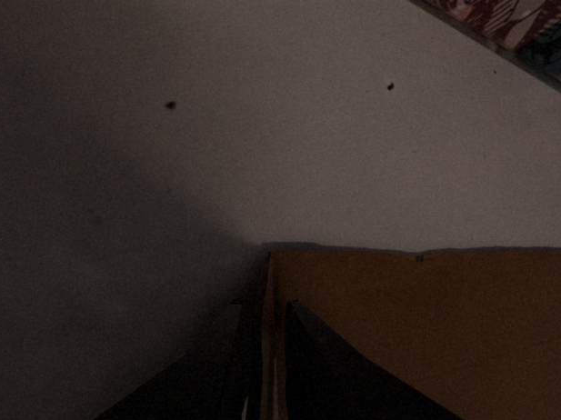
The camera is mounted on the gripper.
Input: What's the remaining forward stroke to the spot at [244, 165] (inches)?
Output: 1.1 in.
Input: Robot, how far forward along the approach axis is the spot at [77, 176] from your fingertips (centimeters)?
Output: Approximately 0.6 cm.
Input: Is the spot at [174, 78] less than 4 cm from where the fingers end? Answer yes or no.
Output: no
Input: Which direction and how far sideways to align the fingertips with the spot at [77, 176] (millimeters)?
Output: It comes to 47 mm to the left.
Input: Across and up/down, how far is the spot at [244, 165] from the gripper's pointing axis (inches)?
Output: You'd move 0.2 in to the left and 1.5 in up.
